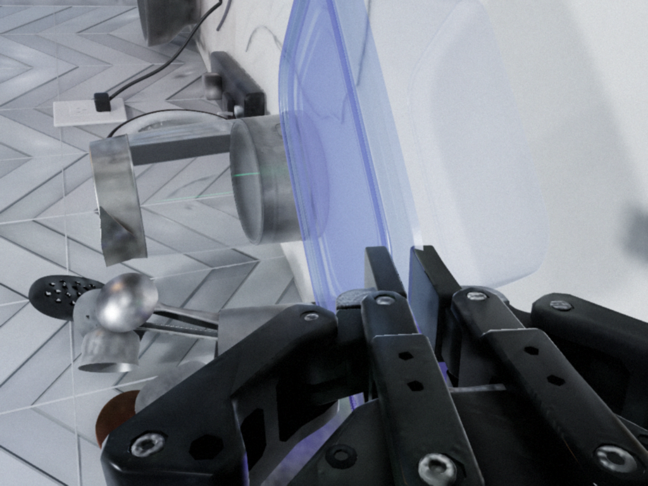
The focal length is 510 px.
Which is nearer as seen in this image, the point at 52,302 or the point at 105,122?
the point at 52,302

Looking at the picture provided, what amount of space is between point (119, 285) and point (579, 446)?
52.0cm

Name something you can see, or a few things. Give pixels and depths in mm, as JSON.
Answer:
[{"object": "glass electric kettle", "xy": [166, 176], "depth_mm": 498}, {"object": "metal utensil", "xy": [105, 343], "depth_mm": 517}, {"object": "steel ladle", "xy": [132, 294], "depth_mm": 523}]

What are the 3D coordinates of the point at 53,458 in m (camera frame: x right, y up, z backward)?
(-0.277, -0.221, -0.518)

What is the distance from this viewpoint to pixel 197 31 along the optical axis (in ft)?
3.737

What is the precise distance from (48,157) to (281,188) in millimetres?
511

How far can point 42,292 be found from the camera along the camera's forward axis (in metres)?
0.564

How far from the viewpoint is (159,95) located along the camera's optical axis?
1.007 meters

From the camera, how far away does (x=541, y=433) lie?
8.0cm

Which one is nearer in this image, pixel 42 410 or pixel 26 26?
pixel 42 410

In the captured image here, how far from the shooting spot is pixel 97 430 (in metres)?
0.511

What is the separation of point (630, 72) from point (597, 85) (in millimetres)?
16

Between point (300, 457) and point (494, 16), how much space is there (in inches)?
14.94

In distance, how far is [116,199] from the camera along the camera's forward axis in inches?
19.11

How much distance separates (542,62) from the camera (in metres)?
0.258

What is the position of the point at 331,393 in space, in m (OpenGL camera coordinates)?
(0.002, -0.036, -0.120)

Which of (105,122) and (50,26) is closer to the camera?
(105,122)

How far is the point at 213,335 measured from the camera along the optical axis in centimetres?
55.9
